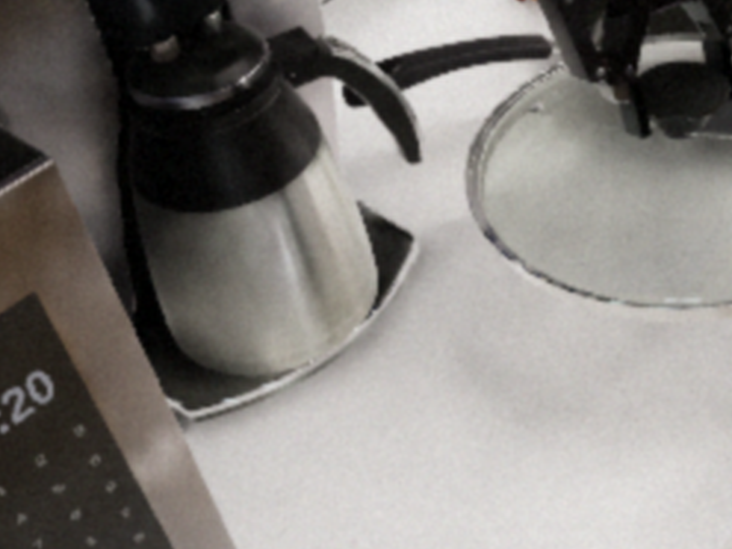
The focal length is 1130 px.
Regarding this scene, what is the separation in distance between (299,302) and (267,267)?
0.117 ft

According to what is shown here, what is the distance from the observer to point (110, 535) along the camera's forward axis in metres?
0.51

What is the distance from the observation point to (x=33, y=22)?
61.2cm

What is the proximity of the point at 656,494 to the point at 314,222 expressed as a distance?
0.26 meters

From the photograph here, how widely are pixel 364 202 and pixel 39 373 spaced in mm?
468

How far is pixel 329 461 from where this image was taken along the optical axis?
70.4cm

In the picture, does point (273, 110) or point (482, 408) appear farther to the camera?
point (482, 408)

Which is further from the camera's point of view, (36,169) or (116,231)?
(116,231)

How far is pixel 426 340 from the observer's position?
0.76 m

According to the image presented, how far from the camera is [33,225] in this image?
413 mm

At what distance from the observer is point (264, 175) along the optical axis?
26.31 inches

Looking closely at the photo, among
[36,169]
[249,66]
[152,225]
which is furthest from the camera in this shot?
[152,225]

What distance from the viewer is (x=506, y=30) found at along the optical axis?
1.03m

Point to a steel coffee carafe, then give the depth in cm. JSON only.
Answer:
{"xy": [275, 231], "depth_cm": 68.5}

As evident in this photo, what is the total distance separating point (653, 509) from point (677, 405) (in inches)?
3.08

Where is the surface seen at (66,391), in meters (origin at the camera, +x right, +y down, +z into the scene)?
(-0.116, 0.045, 0.454)

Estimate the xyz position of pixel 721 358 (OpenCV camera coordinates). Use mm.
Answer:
(227, 54, 705)

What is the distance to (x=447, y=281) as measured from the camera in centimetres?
80.2
